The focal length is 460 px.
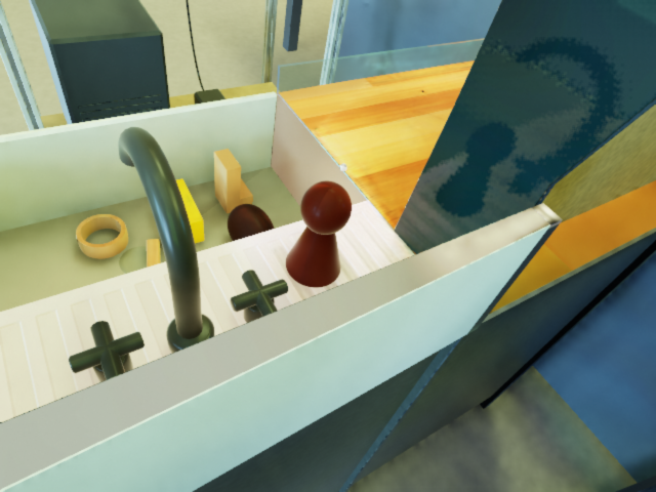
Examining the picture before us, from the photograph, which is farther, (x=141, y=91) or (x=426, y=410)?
(x=141, y=91)

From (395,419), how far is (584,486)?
567mm

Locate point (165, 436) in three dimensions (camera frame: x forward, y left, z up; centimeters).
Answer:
(16.0, 5.7, -6.6)

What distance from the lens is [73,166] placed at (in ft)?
1.295

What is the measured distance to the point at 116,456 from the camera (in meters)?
0.150

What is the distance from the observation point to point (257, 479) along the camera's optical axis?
0.342 meters

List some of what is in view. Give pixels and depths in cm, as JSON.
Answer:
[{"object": "block", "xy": [224, 159], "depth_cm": 42.8}, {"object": "pale wooden ring", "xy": [100, 251], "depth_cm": 39.3}]

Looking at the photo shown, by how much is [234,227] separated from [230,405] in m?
0.255

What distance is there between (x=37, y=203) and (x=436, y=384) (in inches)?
15.88

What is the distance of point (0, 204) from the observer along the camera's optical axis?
1.264 feet

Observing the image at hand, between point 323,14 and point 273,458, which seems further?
point 323,14

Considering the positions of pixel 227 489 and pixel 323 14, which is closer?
pixel 227 489

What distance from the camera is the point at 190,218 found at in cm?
41.0

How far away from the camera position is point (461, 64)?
565mm

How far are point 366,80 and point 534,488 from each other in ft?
2.368

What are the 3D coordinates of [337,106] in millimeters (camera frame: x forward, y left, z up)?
(456, -10, 140)

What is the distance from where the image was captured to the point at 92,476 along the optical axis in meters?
0.151

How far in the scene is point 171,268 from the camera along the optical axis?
20.6 cm
